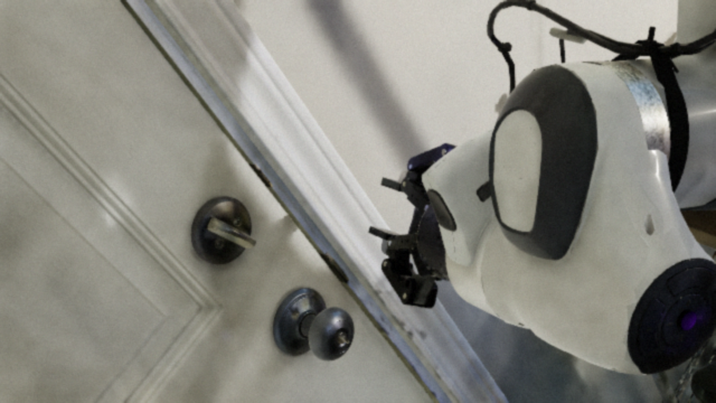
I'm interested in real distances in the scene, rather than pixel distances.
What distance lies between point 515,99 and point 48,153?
36.1cm

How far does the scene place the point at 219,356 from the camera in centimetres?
74.5

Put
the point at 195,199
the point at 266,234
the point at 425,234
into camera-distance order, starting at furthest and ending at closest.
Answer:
the point at 266,234 > the point at 195,199 > the point at 425,234

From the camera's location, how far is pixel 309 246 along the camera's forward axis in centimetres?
80.3

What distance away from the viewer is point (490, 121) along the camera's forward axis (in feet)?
3.183

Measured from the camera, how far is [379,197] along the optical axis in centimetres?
85.3

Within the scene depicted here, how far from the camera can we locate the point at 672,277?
1.385 feet

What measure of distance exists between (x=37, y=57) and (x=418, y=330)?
51.2 cm

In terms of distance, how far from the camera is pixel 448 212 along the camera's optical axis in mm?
535

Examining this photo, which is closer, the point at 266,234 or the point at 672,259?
the point at 672,259

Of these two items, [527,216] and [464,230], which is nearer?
[527,216]

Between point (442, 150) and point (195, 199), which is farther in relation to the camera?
point (195, 199)

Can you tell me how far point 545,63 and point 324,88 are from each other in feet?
1.253

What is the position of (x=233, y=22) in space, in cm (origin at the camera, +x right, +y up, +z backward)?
(-10.5, 15.0, -67.8)

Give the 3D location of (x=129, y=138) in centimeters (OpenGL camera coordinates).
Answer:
(-18.5, 5.1, -65.0)

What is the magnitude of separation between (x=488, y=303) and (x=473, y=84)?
45.7 cm

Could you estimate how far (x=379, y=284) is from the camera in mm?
858

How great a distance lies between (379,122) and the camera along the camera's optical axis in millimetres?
836

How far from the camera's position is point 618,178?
429mm

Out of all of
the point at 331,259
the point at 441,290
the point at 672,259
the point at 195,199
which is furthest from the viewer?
the point at 441,290

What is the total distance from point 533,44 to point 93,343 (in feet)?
2.112

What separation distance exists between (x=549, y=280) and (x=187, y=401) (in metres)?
0.396

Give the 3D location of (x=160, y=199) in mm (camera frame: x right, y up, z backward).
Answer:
(-166, 1, -678)
